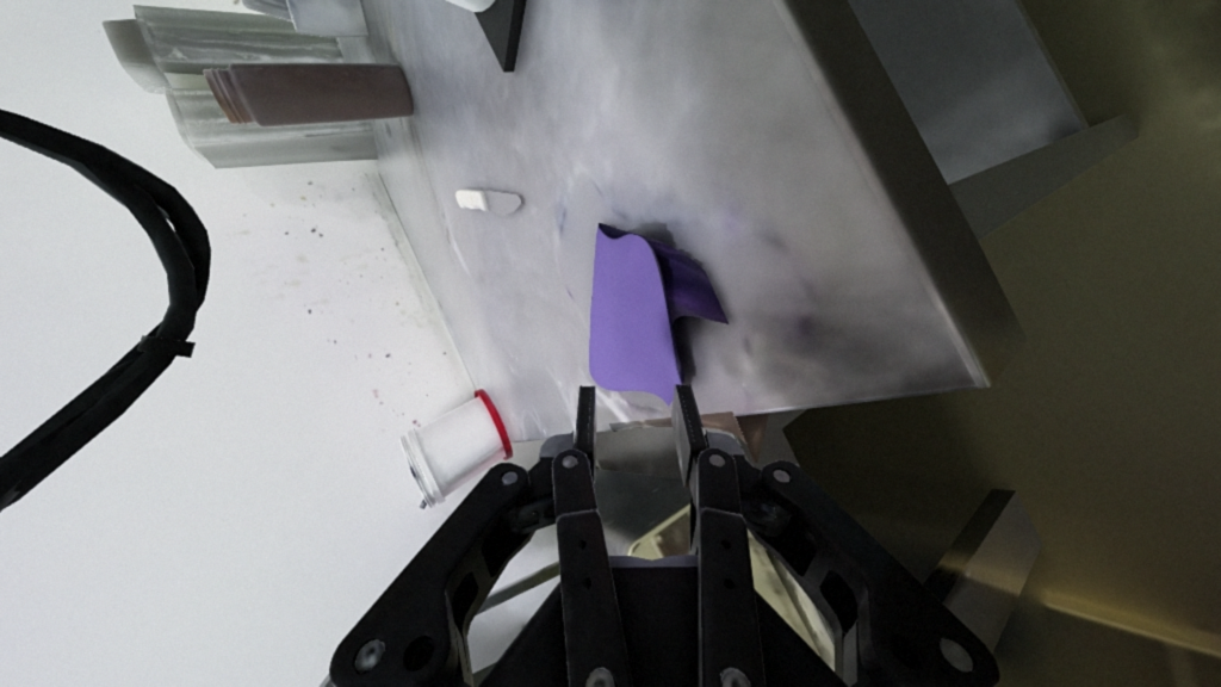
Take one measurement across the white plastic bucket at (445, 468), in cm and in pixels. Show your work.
Physical size: about 15.7 cm
Edge pixels: (438, 417), (468, 481)
Size in the image = sqrt((468 - 438)^2 + (481 - 417)^2) = 71 px
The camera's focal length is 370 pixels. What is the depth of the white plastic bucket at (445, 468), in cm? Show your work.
Distance from the camera = focal length * physical size / size in the image = 370 * 15.7 / 71 = 81.8 cm
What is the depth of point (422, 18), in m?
0.343
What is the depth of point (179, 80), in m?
0.707
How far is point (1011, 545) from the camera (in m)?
0.755
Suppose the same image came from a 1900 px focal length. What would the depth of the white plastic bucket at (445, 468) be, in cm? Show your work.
Distance from the camera = focal length * physical size / size in the image = 1900 * 15.7 / 71 = 420.1 cm
